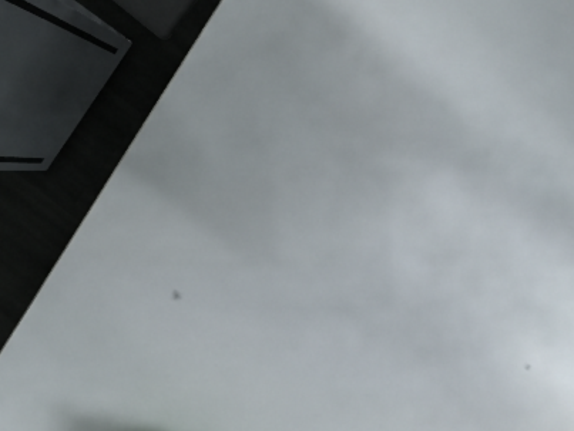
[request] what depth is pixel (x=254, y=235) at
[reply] roughly 23 cm
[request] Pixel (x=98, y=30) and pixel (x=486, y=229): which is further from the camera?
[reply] pixel (x=98, y=30)
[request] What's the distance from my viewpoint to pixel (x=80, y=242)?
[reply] roughly 23 cm
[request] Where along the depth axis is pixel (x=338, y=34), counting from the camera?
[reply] roughly 22 cm
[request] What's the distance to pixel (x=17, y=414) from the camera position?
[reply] roughly 24 cm
